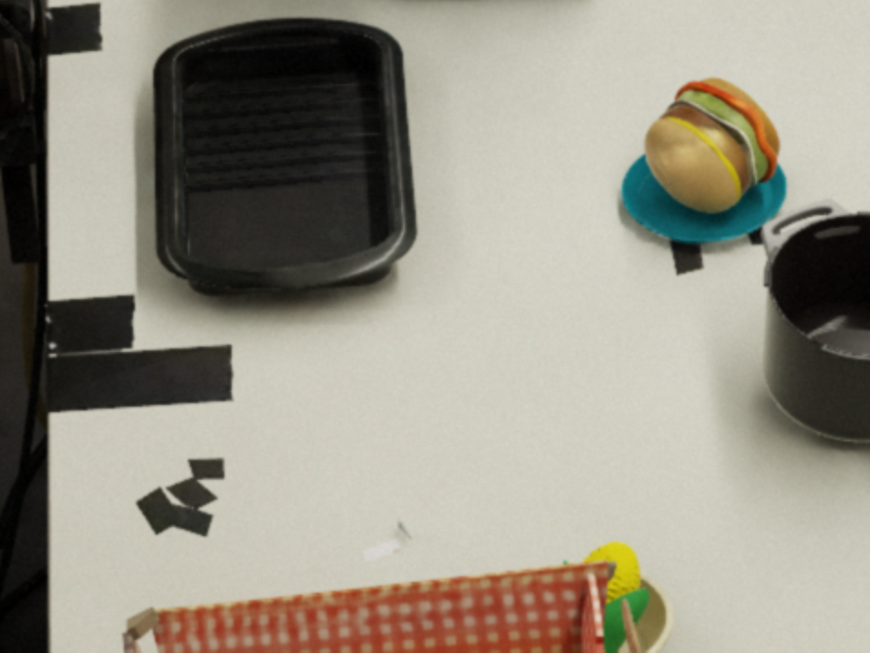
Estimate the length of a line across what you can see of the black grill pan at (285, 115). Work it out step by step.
True size ≈ 15.5 cm
Edges: (155, 164), (410, 145)
Apparent size = √((410 − 155)² + (164 − 145)²) = 256 px
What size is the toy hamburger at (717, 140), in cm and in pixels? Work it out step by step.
True size ≈ 7.6 cm
Edges: (667, 191), (756, 102)
Apparent size = √((756 − 667)² + (191 − 102)²) = 126 px
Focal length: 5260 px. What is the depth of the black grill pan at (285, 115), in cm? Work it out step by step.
Distance from the camera = focal length × true size / apparent size = 5260 × 15.5 / 256 = 318.5 cm
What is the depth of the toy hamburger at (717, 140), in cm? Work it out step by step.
Distance from the camera = focal length × true size / apparent size = 5260 × 7.6 / 126 = 317.3 cm
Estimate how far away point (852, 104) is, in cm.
323.0
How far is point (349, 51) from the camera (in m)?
3.273
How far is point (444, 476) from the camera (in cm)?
299.0
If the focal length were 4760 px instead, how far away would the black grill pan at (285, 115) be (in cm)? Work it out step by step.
Distance from the camera = focal length × true size / apparent size = 4760 × 15.5 / 256 = 288.2 cm
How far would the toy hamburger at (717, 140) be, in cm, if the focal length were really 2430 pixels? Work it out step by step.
Distance from the camera = focal length × true size / apparent size = 2430 × 7.6 / 126 = 146.6 cm
